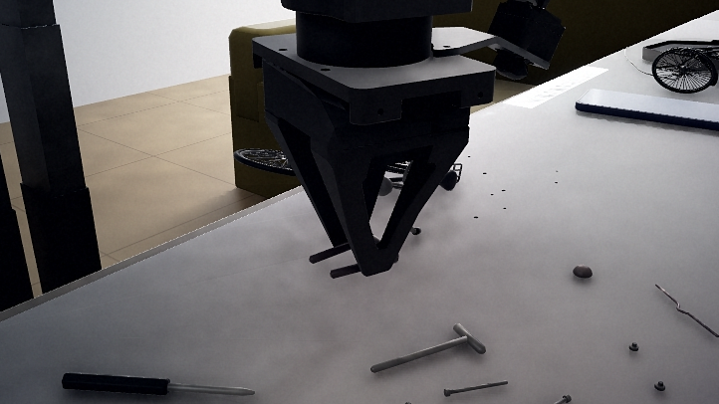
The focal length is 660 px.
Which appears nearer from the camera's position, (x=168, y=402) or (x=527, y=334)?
(x=168, y=402)

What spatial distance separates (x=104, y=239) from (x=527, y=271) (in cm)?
185.8

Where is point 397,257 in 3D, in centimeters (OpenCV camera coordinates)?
(1.8, 2.7, 31.9)

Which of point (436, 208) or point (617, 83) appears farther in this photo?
point (617, 83)

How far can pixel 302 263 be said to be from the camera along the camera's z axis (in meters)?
0.369

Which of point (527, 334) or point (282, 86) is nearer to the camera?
point (282, 86)

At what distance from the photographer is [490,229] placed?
0.413 m

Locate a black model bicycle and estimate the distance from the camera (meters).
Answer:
[264, 165], 0.369 meters

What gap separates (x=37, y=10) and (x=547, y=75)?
66.65 inches

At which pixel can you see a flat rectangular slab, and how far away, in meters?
(656, 111), 0.632 meters

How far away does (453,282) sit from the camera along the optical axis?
353 mm

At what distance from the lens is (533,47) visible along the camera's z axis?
314mm

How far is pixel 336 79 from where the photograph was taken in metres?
0.241

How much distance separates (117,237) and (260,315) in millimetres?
1837

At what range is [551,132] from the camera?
1.961 feet

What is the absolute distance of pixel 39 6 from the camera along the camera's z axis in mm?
748

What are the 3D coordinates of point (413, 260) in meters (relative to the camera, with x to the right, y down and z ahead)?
(0.031, 0.033, 0.374)

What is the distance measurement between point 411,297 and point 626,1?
1.848 meters

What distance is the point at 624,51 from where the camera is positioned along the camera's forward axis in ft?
3.120
